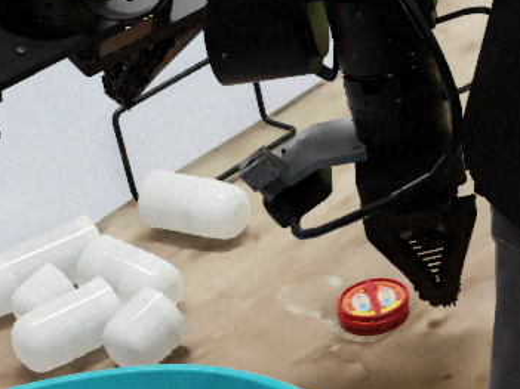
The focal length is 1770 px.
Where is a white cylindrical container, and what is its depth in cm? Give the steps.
Position in the image: (224, 215)
Opposite edges: (192, 203), (248, 217)
Span in pixels = √((248 − 192)² + (217 − 203)²) = 58 px
True span ≈ 4.4 cm
Depth = focal length × true span ÷ span in pixels = 1770 × 4.4 ÷ 58 = 134.3 cm
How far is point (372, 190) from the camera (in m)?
1.043
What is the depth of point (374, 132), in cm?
105.3
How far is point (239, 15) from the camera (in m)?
1.036
